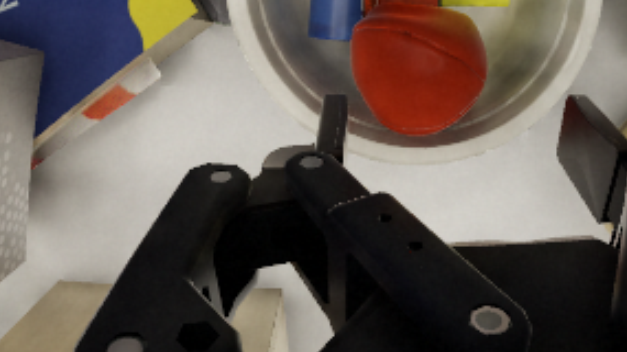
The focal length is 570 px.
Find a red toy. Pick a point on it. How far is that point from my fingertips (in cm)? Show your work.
Where the fingertips would meet: at (453, 115), depth ≈ 16.9 cm
Red toy: at (397, 82), depth ≈ 21.1 cm
Forward = object depth − fingertip depth = 21.1 − 16.9 = 4.2 cm
Right of the fingertips ≈ -1.5 cm
Down from the fingertips ≈ -1.1 cm
Total distance = √(forward² + right² + down²) = √(4.2² + (-1.5)² + (-1.1)²) = 4.6 cm
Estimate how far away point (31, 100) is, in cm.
22.9
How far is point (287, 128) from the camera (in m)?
0.288
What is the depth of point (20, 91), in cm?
21.8
